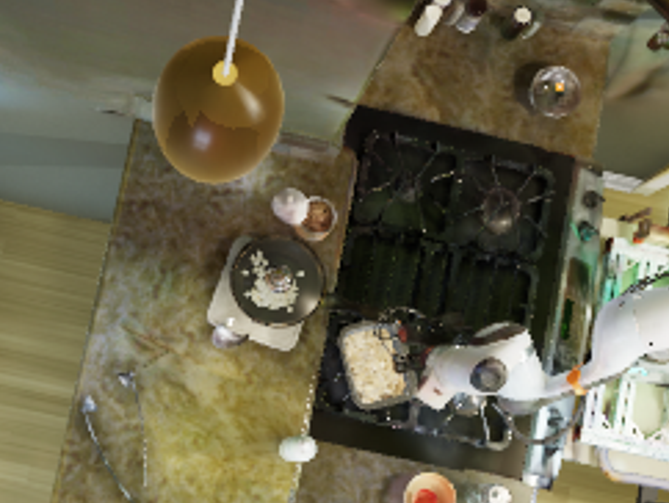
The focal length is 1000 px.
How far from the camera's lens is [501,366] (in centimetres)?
187.6

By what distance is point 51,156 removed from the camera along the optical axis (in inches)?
100.56

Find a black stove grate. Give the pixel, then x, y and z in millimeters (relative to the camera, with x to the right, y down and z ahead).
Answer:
(355,214), at (43, -83, 2335)

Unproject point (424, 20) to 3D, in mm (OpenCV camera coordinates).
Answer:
(202, -534, 2426)

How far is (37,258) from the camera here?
3107 mm

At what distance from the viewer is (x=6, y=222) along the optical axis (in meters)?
3.113

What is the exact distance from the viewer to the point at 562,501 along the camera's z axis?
3.258m

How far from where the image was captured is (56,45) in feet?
6.092

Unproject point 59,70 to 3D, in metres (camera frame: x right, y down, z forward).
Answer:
(-0.549, -0.361, 1.974)

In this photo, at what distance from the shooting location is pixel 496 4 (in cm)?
248.8

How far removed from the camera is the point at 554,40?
255.2 centimetres

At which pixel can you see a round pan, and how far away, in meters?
[291,277], 2.064 meters
